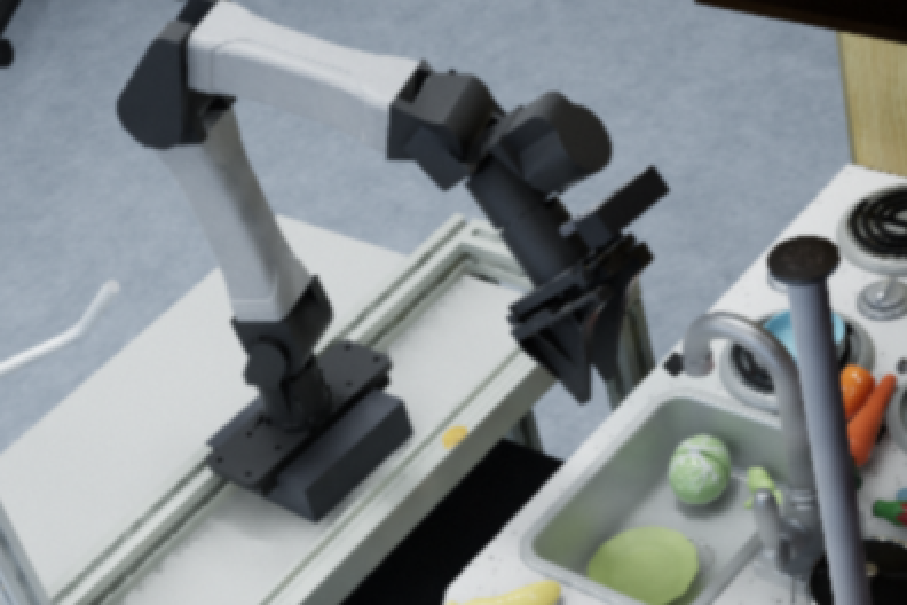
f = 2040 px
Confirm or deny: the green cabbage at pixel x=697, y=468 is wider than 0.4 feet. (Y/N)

N

